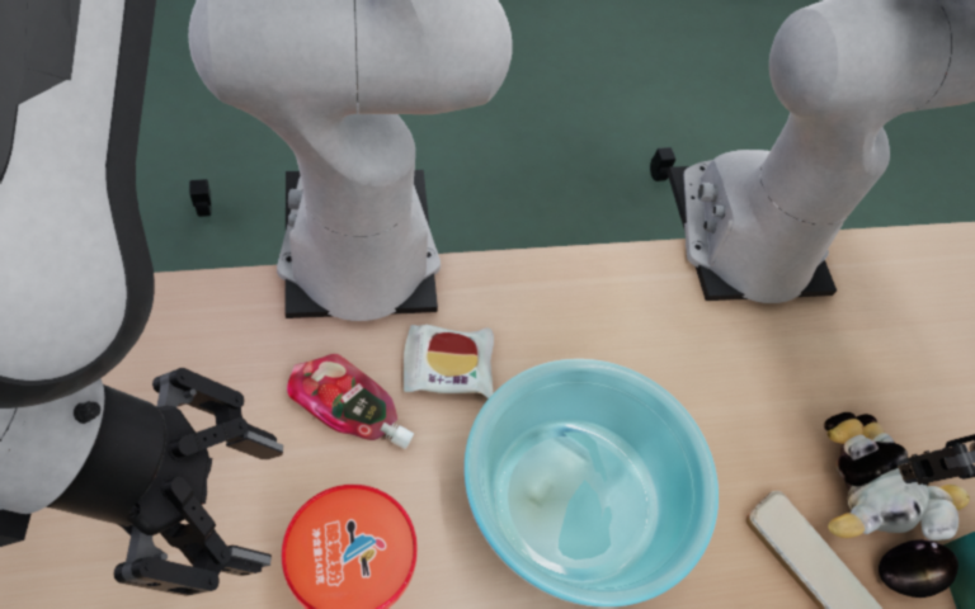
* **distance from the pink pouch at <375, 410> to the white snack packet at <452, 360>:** 0.104m.
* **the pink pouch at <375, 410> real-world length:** 0.123m.
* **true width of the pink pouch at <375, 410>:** 0.068m.
